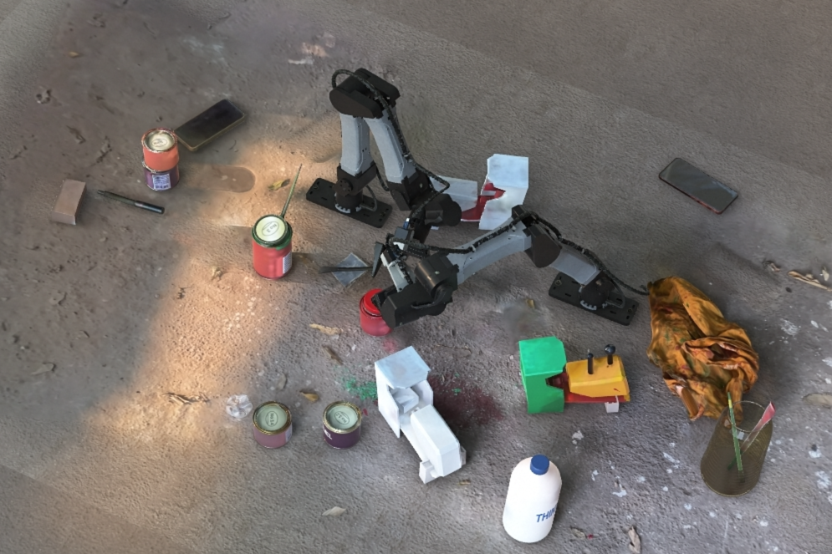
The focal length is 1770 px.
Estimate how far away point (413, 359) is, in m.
3.697
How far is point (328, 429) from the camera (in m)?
3.704
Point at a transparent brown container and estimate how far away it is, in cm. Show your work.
Pixel: (727, 447)
Endpoints: (721, 495), (752, 401)
Size in pixels = √((752 - 721)² + (495 - 401)²) = 99 px
Real size ≈ 21.7 cm
Distance from the camera = focal length × real size / size in pixels = 1770 × 21.7 / 99 = 388.0 cm
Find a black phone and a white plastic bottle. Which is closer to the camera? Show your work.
Black phone: pixel (684, 178), depth ≈ 427.2 cm
White plastic bottle: pixel (523, 523), depth ≈ 357.3 cm
Comparison: 357.3 < 427.2
Closer: white plastic bottle
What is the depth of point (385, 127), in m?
3.830
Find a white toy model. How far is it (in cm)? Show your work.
Pixel: (411, 369)
Endpoints: (390, 355), (441, 476)
Size in pixels = √((441 - 390)² + (476 - 355)²) = 131 px
Real size ≈ 27.3 cm
Distance from the camera = focal length × real size / size in pixels = 1770 × 27.3 / 131 = 368.9 cm
